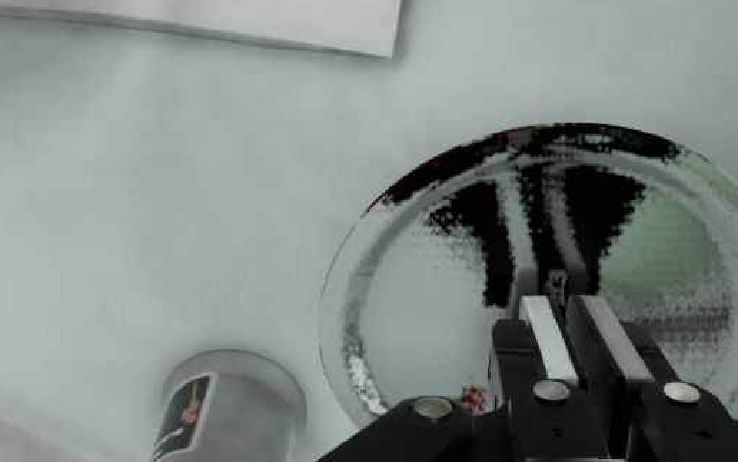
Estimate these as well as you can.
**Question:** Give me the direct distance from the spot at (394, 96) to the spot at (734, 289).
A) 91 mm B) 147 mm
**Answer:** A

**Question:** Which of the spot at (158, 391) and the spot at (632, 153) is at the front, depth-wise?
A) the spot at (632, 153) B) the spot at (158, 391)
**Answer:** A

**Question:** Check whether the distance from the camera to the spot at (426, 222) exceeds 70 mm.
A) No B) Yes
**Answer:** B

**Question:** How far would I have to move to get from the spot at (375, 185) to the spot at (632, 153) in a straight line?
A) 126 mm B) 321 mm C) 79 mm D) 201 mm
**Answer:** C

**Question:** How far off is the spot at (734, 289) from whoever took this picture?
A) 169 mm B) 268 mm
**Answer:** A

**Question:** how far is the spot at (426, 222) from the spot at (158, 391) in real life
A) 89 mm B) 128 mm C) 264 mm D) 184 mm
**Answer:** B

